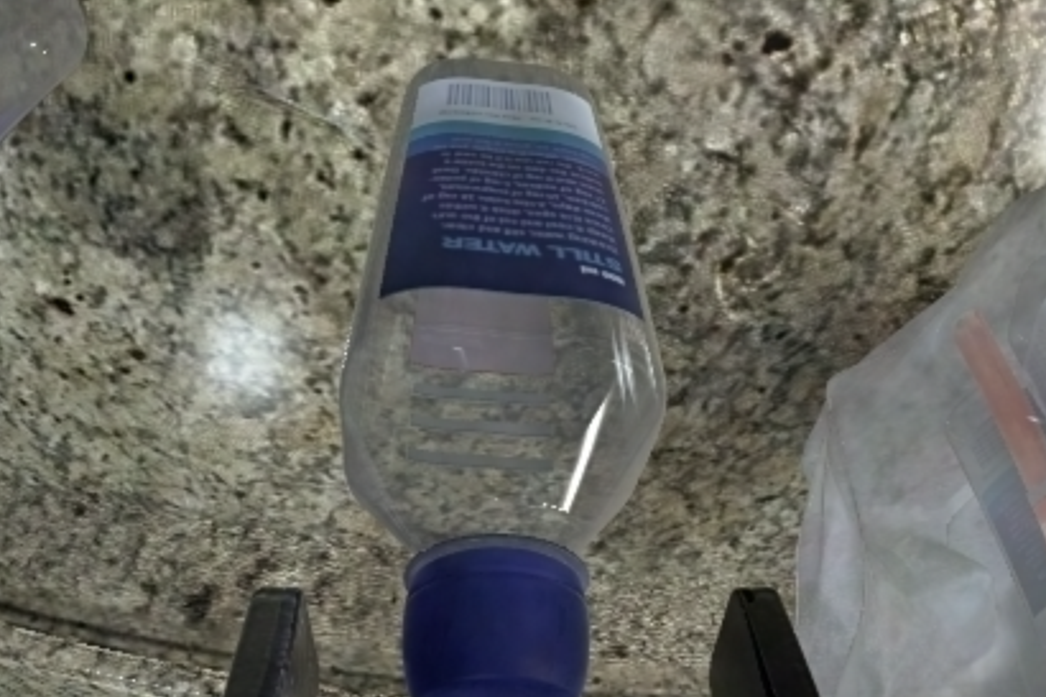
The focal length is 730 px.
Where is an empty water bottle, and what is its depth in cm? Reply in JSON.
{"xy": [470, 386], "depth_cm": 11.9}
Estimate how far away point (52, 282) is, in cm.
27.5
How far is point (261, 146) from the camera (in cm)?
23.2
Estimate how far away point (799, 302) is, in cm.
27.8
